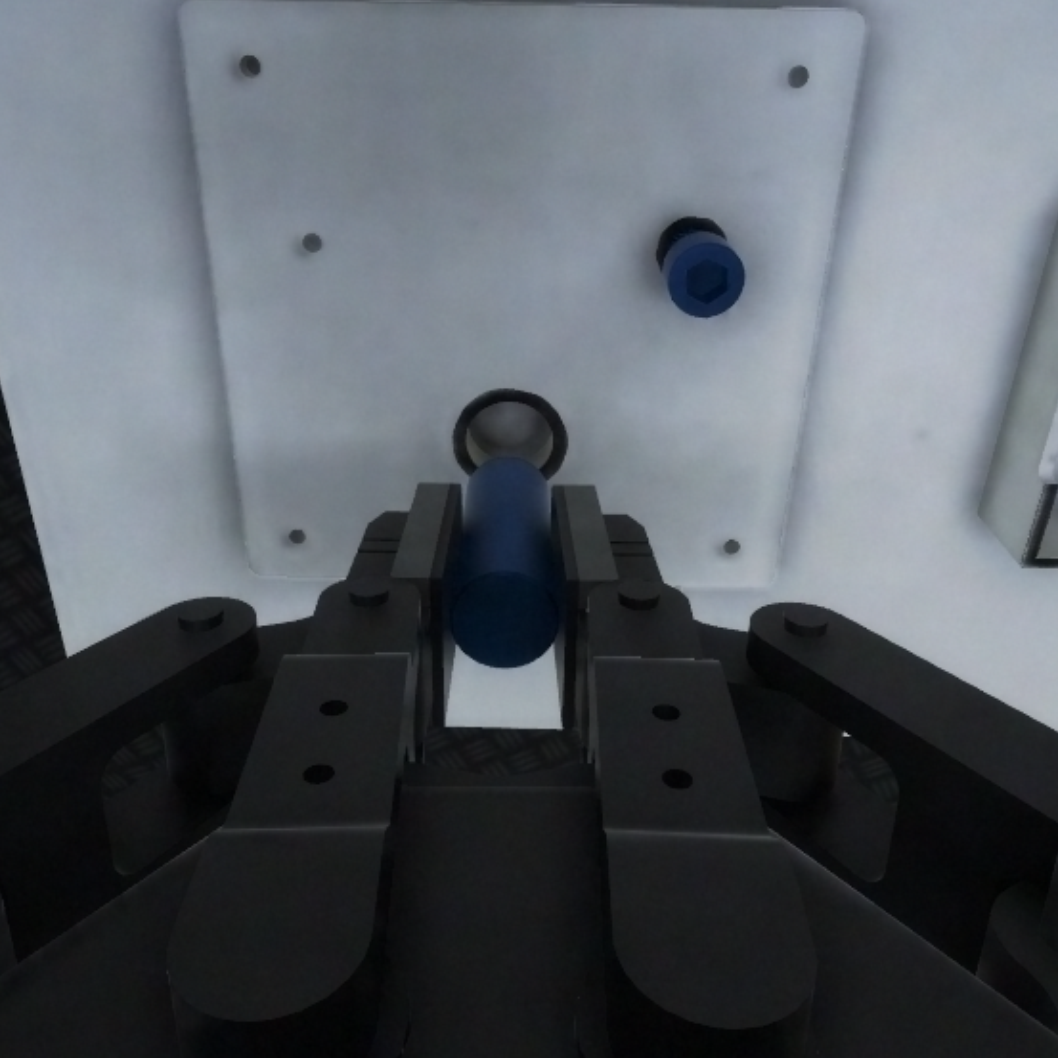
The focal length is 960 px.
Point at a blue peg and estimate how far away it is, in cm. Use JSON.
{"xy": [498, 630], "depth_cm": 13.6}
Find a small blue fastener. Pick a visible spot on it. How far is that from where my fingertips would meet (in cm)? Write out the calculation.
Where the fingertips would meet: pixel (505, 557), depth: about 15.3 cm
Small blue fastener: pixel (718, 270), depth: about 15.8 cm
Ahead = object depth - fingertip depth = 15.8 - 15.3 = 0.5 cm
Right of the fingertips: about 3.5 cm
Down from the fingertips: about -4.7 cm
Straight-line distance = sqrt(ahead^2 + right^2 + down^2) = sqrt(0.5^2 + 3.5^2 + (-4.7)^2) = 5.9 cm
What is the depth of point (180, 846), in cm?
10.3
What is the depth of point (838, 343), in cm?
18.8
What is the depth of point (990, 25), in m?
0.162
